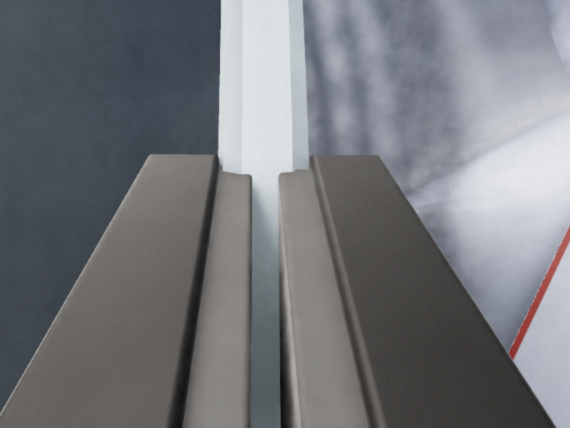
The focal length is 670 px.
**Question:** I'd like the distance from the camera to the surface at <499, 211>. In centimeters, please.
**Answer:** 10.5 cm.

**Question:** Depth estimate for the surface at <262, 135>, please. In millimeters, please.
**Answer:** 61 mm.

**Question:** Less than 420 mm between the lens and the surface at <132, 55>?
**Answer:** Yes.

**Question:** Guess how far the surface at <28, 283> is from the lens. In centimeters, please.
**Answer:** 15.7 cm.

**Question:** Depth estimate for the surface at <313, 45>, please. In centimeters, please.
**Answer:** 15.1 cm.

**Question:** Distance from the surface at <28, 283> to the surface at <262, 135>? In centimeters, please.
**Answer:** 11.5 cm.

